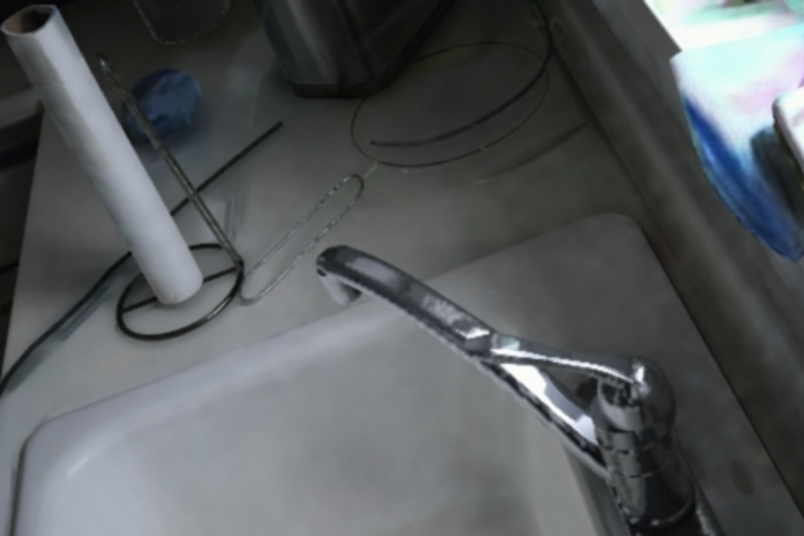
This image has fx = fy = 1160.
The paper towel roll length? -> 28.4 centimetres
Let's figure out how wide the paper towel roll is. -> 4.5 centimetres
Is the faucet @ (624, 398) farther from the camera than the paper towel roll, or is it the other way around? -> the paper towel roll
